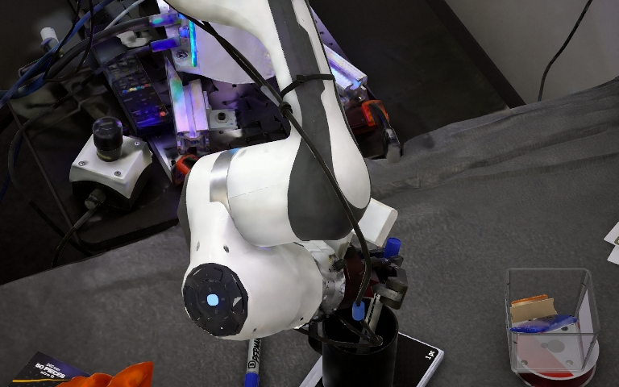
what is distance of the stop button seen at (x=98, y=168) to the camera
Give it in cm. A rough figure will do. 229
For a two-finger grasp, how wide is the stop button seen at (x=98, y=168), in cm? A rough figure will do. 9
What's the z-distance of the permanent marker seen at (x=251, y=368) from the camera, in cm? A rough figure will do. 212
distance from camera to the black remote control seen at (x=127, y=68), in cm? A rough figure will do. 246
